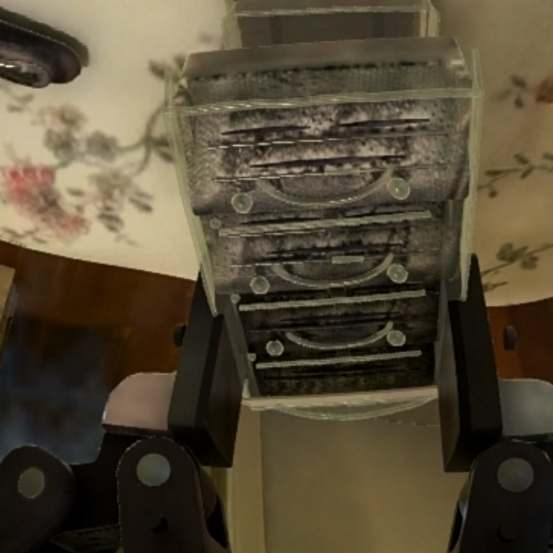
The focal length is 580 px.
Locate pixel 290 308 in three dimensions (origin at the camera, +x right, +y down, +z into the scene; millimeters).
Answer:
(2, 6, 106)

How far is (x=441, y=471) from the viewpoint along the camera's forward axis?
6.211 ft

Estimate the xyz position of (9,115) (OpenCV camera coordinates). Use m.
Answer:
(-0.091, -0.050, 0.176)

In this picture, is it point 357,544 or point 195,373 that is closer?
point 195,373

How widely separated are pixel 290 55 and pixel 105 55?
10.2 centimetres

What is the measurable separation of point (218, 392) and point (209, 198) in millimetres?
33

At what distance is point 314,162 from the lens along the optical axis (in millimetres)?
80

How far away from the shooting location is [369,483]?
1753mm

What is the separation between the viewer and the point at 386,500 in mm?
1739

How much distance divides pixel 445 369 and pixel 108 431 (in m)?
0.06

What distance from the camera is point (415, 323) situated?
104 mm

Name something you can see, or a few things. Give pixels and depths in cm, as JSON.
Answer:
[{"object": "clear razor cartridge pack", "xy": [345, 323], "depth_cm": 10.5}]

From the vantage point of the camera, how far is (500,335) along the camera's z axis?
0.34 metres

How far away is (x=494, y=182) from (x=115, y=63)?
0.13 m

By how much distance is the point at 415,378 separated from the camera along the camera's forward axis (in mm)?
116

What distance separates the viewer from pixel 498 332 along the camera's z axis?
0.34 m
